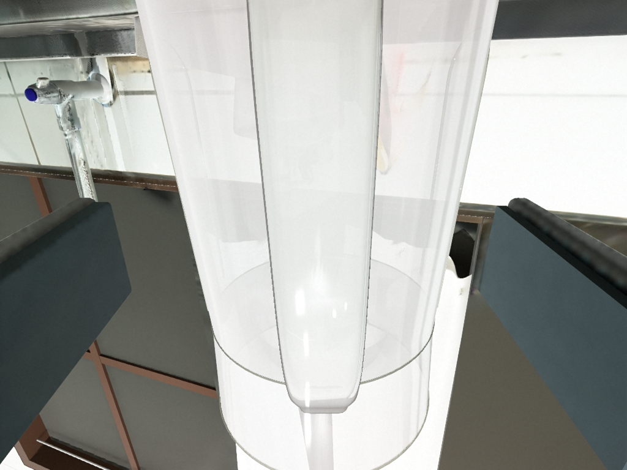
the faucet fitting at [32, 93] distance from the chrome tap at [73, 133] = 6cm
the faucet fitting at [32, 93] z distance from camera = 44cm
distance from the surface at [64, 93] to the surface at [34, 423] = 132cm
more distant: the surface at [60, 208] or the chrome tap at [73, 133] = the chrome tap at [73, 133]
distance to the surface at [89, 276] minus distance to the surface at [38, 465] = -119cm
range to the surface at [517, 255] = 7cm
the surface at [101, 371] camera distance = 101cm
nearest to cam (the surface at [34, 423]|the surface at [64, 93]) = the surface at [64, 93]
